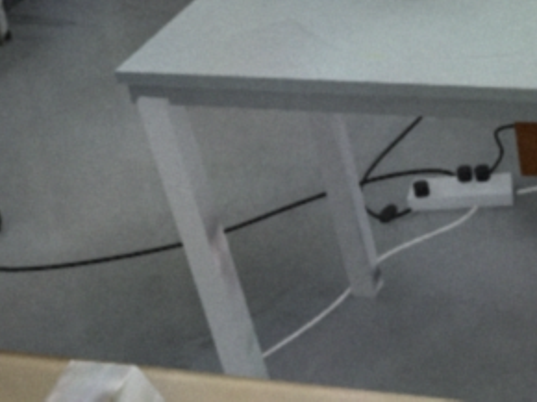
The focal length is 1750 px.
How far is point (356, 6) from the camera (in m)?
2.795
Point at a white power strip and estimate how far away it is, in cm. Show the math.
Pixel: (450, 199)
Endpoints: (407, 195), (512, 188)
Apparent span = √((512 - 407)² + (195 - 188)²) = 105 px
True span ≈ 22.6 cm
Depth = focal length · true span / apparent span = 1750 · 22.6 / 105 = 376.7 cm
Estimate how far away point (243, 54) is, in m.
2.685
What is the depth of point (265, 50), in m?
2.686
